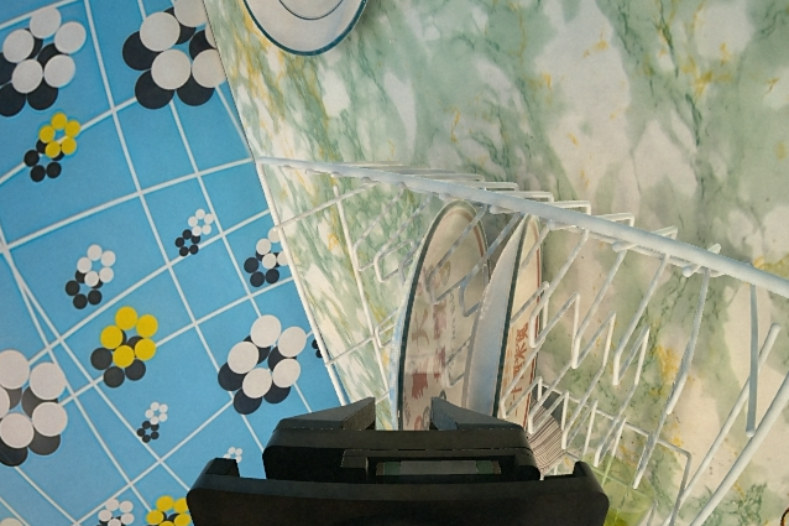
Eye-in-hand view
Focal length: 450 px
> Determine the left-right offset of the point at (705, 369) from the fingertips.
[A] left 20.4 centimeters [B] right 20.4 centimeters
B
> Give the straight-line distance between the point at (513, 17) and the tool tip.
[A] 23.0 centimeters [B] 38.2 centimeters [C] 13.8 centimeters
A
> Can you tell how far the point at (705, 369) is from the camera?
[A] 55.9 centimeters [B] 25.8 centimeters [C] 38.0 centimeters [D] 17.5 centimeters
B
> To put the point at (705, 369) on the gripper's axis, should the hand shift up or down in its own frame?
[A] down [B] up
A
